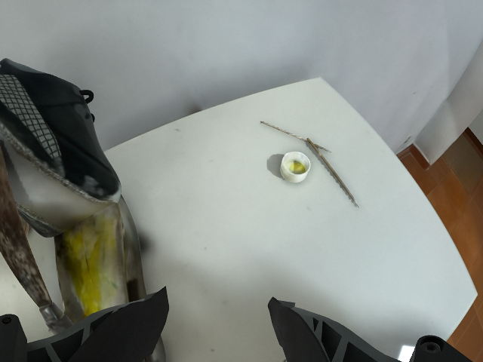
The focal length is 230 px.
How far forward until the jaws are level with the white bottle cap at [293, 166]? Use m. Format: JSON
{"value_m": 0.159}
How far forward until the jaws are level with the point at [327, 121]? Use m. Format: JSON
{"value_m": 0.196}
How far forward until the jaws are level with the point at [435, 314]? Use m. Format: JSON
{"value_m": 0.067}
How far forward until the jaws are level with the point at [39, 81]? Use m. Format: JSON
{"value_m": 0.024}
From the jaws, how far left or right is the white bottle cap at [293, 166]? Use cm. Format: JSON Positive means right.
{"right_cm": 6.7}
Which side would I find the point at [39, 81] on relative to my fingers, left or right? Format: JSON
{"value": "left"}
